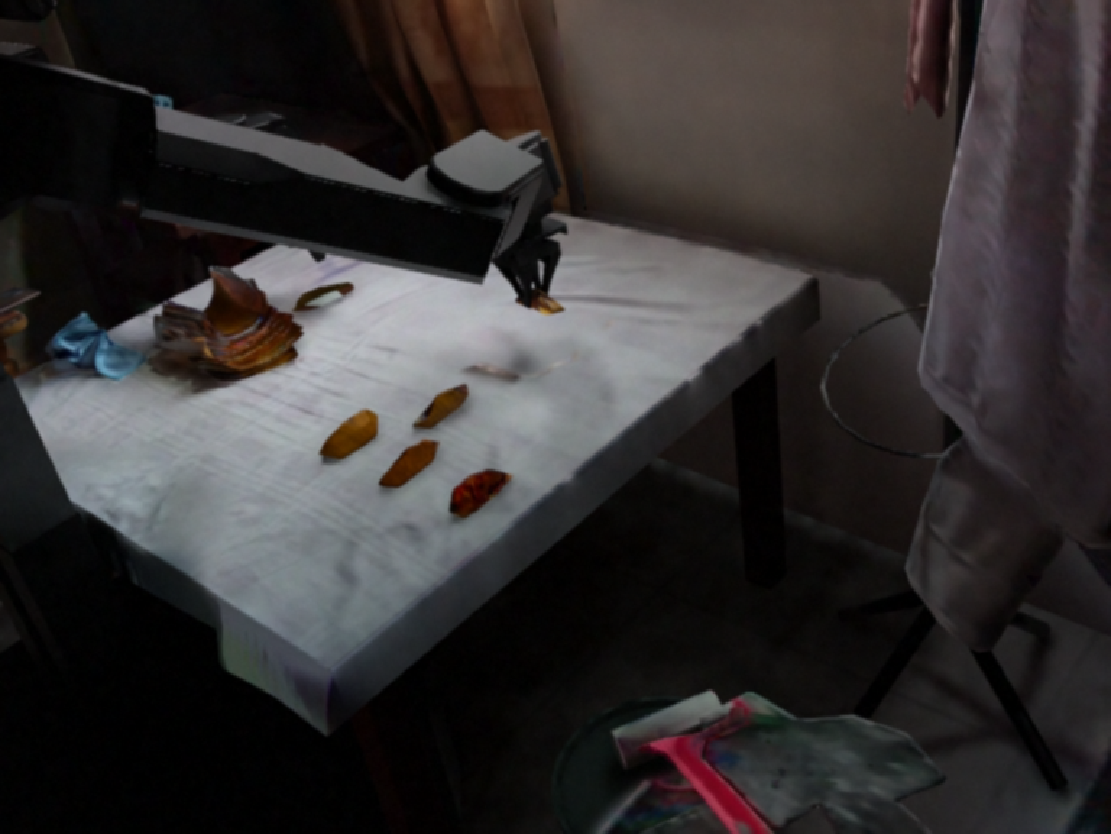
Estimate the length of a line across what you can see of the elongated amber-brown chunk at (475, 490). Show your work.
Physical size: about 7.1 cm
Edges: (451, 512), (498, 470)
Apparent size = sqrt((498 - 451)^2 + (512 - 470)^2) = 63 px
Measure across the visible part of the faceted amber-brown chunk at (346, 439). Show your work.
Physical size: about 8.3 cm
Edges: (325, 456), (377, 416)
Apparent size = sqrt((377 - 325)^2 + (456 - 416)^2) = 66 px
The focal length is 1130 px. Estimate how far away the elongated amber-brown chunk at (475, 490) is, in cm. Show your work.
Depth = focal length * physical size / apparent size = 1130 * 7.1 / 63 = 127.3 cm
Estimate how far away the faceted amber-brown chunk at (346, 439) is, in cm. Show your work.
Depth = focal length * physical size / apparent size = 1130 * 8.3 / 66 = 142.1 cm
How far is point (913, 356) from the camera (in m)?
1.646
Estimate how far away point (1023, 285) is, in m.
1.026
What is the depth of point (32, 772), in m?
1.391
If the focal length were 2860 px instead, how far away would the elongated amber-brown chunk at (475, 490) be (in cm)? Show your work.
Depth = focal length * physical size / apparent size = 2860 * 7.1 / 63 = 322.3 cm
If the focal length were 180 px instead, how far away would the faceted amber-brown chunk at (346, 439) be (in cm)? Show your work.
Depth = focal length * physical size / apparent size = 180 * 8.3 / 66 = 22.6 cm
